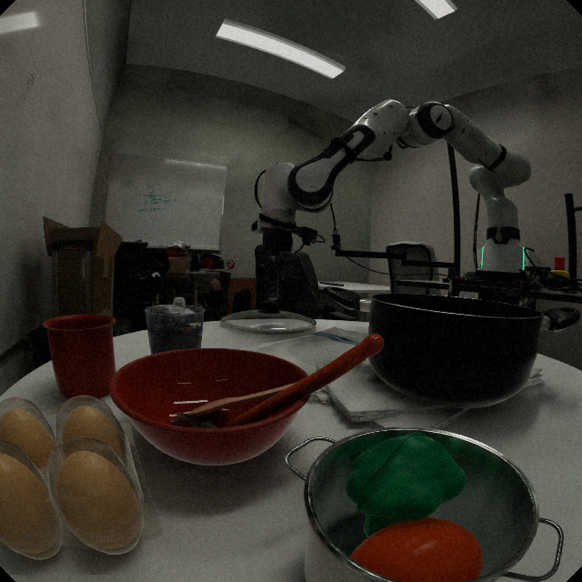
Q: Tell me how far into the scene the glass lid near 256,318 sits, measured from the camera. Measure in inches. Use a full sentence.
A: From the lens, the glass lid near 256,318 is about 24.9 inches away.
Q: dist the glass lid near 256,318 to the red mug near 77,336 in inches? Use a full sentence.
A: Going straight from the glass lid near 256,318 to the red mug near 77,336 covers 17.4 inches.
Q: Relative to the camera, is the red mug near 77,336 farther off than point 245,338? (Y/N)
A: N
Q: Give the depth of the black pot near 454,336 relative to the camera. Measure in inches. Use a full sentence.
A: The distance between the lens and the black pot near 454,336 is 8.8 inches.
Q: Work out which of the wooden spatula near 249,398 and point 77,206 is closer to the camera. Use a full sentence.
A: Of the wooden spatula near 249,398 and point 77,206, the camera is closer to the wooden spatula near 249,398.
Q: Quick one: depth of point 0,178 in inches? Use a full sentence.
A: In this image, the depth of point 0,178 is roughly 18.5 inches.
